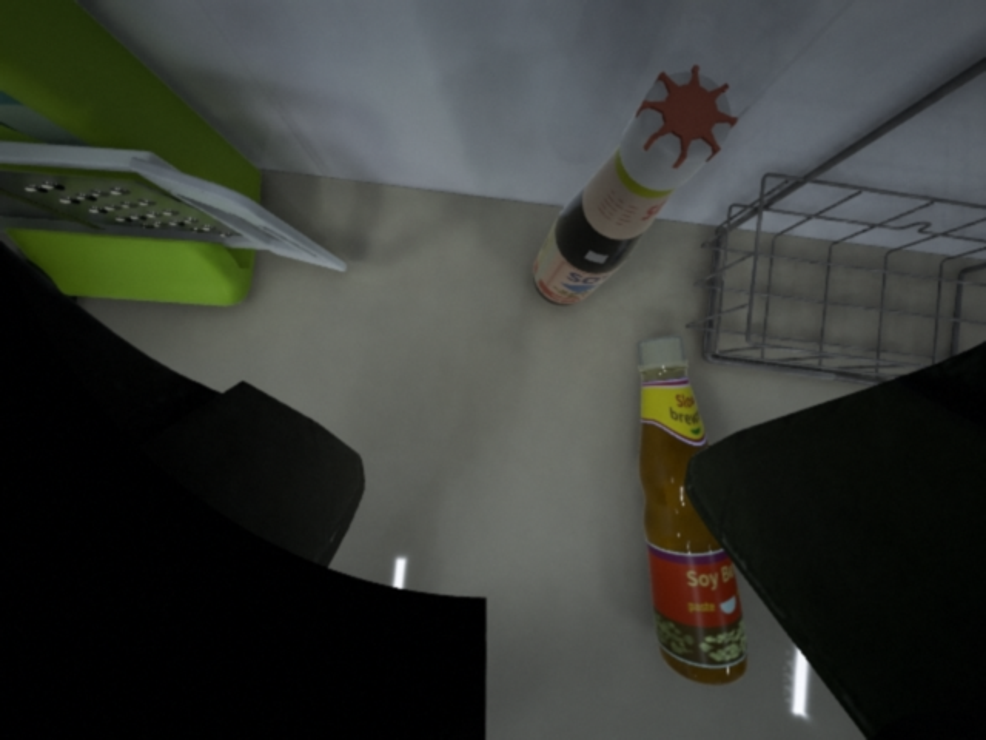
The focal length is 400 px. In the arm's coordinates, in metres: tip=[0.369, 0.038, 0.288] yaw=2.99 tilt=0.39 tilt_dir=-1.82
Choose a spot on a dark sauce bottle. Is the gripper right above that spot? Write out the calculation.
Dark sauce bottle: at (586, 235)
Where the gripper would land: (492, 406)
Error right in the image: about 0.041 m
Error up in the image: about 0.089 m
Image right, in the arm's axes = (cos(yaw), sin(yaw)) = (cos(2.99), sin(2.99)) = (-0.989, 0.151)
Image up, in the arm's axes = (-sin(yaw), cos(yaw)) = (-0.151, -0.989)
Move = error right * image right + error up * image up = 0.041 * (-0.989, 0.151) + 0.089 * (-0.151, -0.989) = (-0.054, -0.082) m
Target = tip + move = (0.369, 0.038) + (-0.054, -0.082) = (0.315, -0.044) m
Length of the move = sqrt((-0.054)^2 + (-0.082)^2) = 0.098 m
Lined up (within 0.02 m)? 0.098 >= 0.02, so no
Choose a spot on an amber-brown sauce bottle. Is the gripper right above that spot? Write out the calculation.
Amber-brown sauce bottle: at (703, 574)
Where the gripper would land: (492, 406)
Error right in the image: about 0.133 m
Error up in the image: about -0.105 m
Image right, in the arm's axes = (cos(yaw), sin(yaw)) = (cos(2.99), sin(2.99)) = (-0.989, 0.151)
Image up, in the arm's axes = (-sin(yaw), cos(yaw)) = (-0.151, -0.989)
Move = error right * image right + error up * image up = 0.133 * (-0.989, 0.151) + (-0.105) * (-0.151, -0.989) = (-0.116, 0.124) m
Target = tip + move = (0.369, 0.038) + (-0.116, 0.124) = (0.253, 0.162) m
Length of the move = sqrt((-0.116)^2 + 0.124^2) = 0.170 m
Lined up (within 0.02 m)? 0.170 >= 0.02, so no
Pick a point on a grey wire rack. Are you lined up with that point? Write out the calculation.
Grey wire rack: at (972, 70)
Where the gripper would land: (492, 406)
Error right in the image: about 0.179 m
Error up in the image: about 0.138 m
Image right, in the arm's axes = (cos(yaw), sin(yaw)) = (cos(2.99), sin(2.99)) = (-0.989, 0.151)
Image up, in the arm's axes = (-sin(yaw), cos(yaw)) = (-0.151, -0.989)
Move = error right * image right + error up * image up = 0.179 * (-0.989, 0.151) + 0.138 * (-0.151, -0.989) = (-0.198, -0.109) m
Target = tip + move = (0.369, 0.038) + (-0.198, -0.109) = (0.171, -0.071) m
Length of the move = sqrt((-0.198)^2 + (-0.109)^2) = 0.226 m
Lined up (within 0.02 m)? 0.226 >= 0.02, so no
